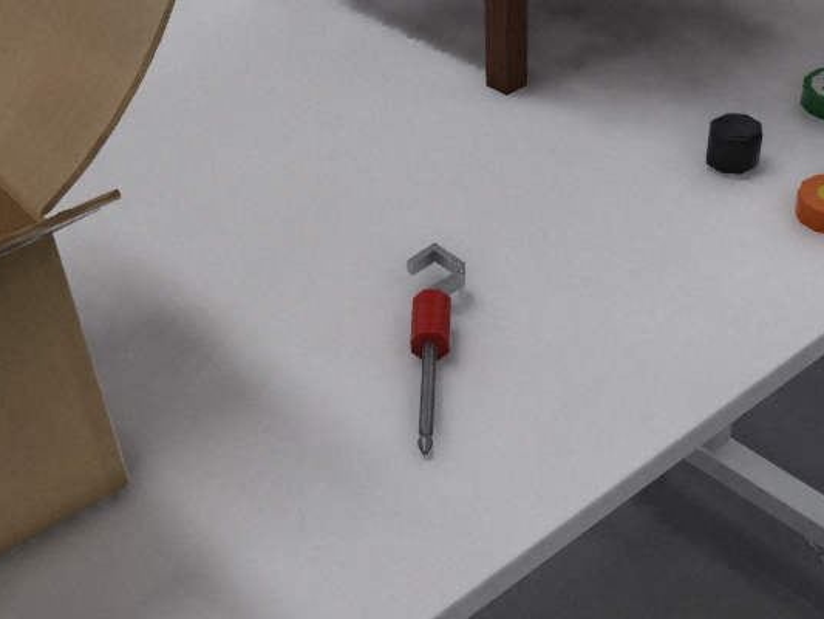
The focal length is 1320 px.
How much is the width of the black cylinder?
2 centimeters
When you look at this photo, can you tell me which of the two, the red grey hooked rod or the hutch, is positioned farther away from the camera that took it?
the hutch
Tell me how far into the scene the black cylinder sits, measured from the camera.
55 centimeters
